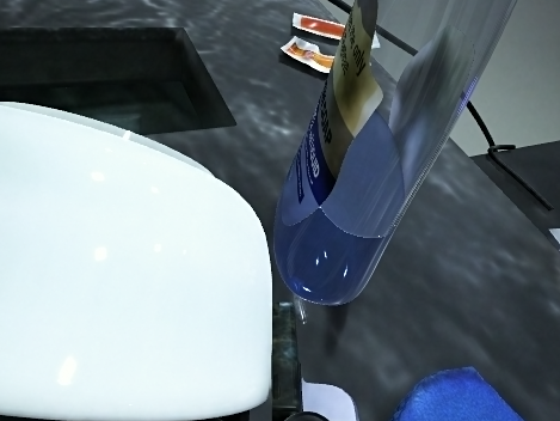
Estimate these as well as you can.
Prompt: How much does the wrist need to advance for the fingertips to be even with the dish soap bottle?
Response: 5.2 cm

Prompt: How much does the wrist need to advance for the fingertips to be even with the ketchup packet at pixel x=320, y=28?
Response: 38.6 cm

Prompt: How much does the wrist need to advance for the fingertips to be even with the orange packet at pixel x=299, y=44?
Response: 33.5 cm

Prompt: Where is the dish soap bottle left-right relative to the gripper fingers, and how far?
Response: 3.5 cm right

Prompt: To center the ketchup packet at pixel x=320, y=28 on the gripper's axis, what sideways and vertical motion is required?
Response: 5.1 cm right, 3.9 cm up

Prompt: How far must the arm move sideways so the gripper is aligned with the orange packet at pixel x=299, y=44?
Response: 2.7 cm right

